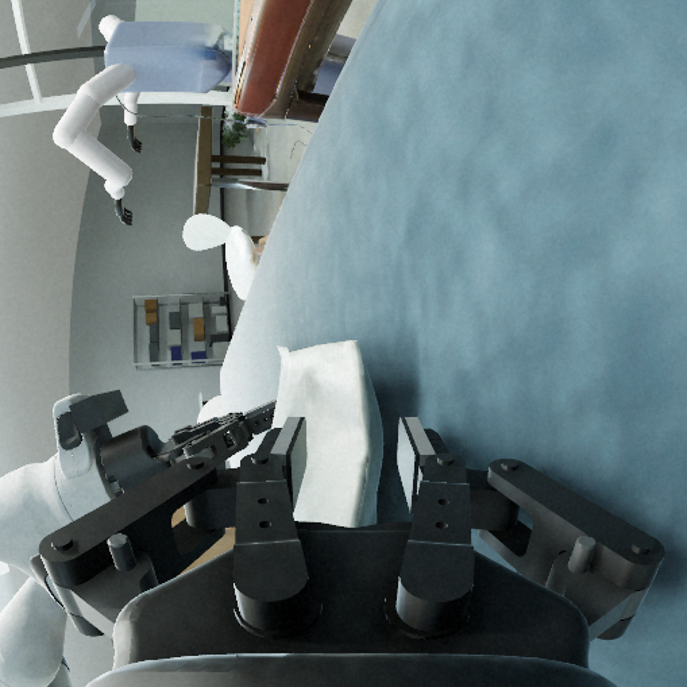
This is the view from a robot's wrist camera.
> At what distance from the camera does the spot at pixel (x=324, y=447) appear?
7.8 in
> what is distance of the spot at pixel (x=331, y=404) to the camera
7.8 in
> Does the gap between the lens and the spot at pixel (x=560, y=294) exceed 6.8 in? Return a boolean.
false
> In this picture, how far from the camera is the spot at pixel (x=215, y=486)?
4.1 in
> From this vantage point, how far off is the spot at pixel (x=338, y=304)?
9.8 in
